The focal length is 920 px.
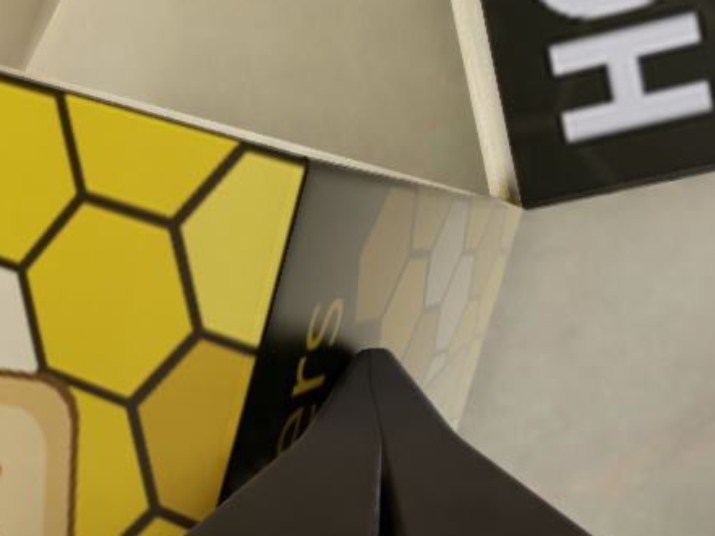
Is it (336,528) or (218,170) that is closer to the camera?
(336,528)

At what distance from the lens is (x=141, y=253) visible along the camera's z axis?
9.3 cm

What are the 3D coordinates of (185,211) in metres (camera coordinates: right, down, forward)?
(-0.017, -0.006, 0.091)

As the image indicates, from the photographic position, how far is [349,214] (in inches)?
4.00

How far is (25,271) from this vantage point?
3.84 inches

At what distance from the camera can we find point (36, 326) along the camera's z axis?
0.319 ft

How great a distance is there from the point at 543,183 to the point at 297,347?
3.3 centimetres

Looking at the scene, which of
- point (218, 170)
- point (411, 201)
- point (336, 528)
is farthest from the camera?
point (411, 201)

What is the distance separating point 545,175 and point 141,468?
54 mm

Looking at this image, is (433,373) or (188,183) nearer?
(188,183)

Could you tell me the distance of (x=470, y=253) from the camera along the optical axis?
0.167 metres

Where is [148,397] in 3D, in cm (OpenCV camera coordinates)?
(-2.1, 1.3, 9.3)

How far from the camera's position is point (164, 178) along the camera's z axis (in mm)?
92

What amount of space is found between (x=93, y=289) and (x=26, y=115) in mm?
20

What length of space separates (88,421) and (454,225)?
0.073 m

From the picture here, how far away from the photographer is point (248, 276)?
0.292ft

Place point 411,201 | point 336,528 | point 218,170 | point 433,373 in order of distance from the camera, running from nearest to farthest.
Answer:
point 336,528
point 218,170
point 411,201
point 433,373

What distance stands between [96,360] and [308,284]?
2.3 centimetres

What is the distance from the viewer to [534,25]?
0.334ft

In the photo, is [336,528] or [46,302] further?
[46,302]

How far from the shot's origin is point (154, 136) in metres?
0.092

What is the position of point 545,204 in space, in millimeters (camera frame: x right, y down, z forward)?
(21, -7, 103)
